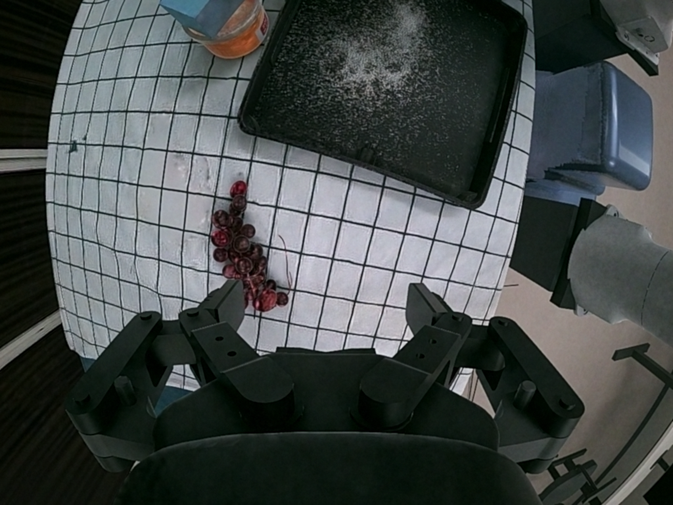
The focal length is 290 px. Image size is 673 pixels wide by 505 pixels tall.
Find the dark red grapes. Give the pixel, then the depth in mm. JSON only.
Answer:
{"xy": [246, 274], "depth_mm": 313}

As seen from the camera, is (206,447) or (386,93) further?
(386,93)

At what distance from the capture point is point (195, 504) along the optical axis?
0.057 feet

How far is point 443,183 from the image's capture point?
0.320 m

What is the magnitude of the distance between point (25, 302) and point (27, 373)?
196 millimetres

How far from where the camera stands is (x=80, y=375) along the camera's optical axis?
60.0 cm

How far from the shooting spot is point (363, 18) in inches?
10.45

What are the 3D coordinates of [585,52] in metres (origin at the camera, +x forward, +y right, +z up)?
(0.354, 0.526, 0.422)

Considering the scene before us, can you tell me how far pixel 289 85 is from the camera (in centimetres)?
28.6

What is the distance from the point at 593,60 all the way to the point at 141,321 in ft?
2.670

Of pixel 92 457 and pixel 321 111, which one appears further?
pixel 92 457

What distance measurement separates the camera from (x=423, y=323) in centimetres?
12.2

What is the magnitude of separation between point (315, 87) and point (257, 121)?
2.93 inches

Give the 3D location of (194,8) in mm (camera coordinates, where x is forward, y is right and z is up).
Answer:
(164, -119, 204)

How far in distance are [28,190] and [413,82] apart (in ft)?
2.615

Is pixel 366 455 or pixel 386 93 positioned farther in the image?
pixel 386 93

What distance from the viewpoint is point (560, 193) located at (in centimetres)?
65.7

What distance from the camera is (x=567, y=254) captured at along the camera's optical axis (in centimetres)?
35.1

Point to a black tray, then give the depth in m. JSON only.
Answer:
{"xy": [317, 91], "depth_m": 0.290}
